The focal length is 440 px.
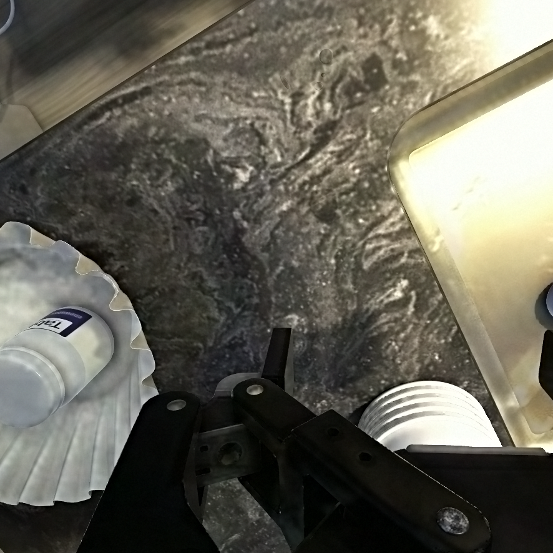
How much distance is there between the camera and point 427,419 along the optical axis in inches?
9.63

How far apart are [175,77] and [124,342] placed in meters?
0.167

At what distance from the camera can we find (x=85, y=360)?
0.266 metres

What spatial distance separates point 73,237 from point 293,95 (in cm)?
15.9

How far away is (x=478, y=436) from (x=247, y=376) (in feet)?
0.570

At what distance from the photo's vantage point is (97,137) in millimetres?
262

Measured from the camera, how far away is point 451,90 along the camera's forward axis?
0.227 metres

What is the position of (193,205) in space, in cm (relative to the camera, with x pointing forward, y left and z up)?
(26.6, 4.8, 4.2)

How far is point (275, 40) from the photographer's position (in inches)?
9.14

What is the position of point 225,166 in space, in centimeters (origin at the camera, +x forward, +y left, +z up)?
(25.7, 2.9, 6.3)

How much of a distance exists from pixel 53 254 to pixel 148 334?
0.248ft

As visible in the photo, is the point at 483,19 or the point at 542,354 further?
the point at 483,19

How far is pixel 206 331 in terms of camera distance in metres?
0.292

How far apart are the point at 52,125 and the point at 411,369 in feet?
3.694

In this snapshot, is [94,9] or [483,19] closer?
[483,19]

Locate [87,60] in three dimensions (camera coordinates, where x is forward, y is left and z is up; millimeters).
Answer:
(1055, 431, 497)

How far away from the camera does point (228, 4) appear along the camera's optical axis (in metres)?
0.974

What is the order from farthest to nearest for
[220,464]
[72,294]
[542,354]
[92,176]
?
[72,294] → [92,176] → [542,354] → [220,464]

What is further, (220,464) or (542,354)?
(542,354)

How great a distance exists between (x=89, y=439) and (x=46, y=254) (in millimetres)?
121

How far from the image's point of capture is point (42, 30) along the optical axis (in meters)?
1.049

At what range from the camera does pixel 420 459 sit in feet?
0.292

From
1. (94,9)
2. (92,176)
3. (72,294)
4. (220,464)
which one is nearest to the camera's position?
(220,464)
